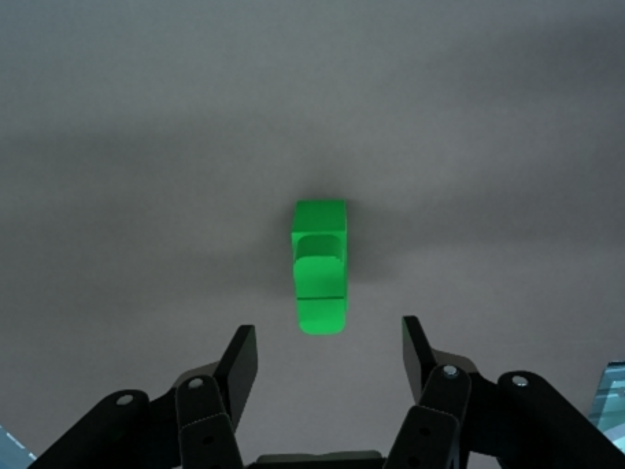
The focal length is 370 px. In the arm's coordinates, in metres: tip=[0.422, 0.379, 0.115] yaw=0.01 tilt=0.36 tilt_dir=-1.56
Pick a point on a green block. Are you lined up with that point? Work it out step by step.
Green block: pixel (317, 237)
Going straight down, the gripper lands at: (330, 274)
Offset right in the picture: about -0.008 m
Offset up in the picture: about 0.013 m
Picture right, in the arm's axes = (cos(yaw), sin(yaw)) = (cos(0.01), sin(0.01)) = (1.000, 0.010)
Picture up, in the arm's axes = (-sin(yaw), cos(yaw)) = (-0.010, 1.000)
Move = offset right * picture right + offset up * picture up = -0.008 * (1.000, 0.010) + 0.013 * (-0.010, 1.000) = (-0.008, 0.013) m
Target = tip + move = (0.422, 0.379) + (-0.008, 0.013) = (0.414, 0.392) m
Length of the move = sqrt((-0.008)^2 + 0.013^2) = 0.015 m
Lined up (within 0.02 m)? 0.015 < 0.02, so yes
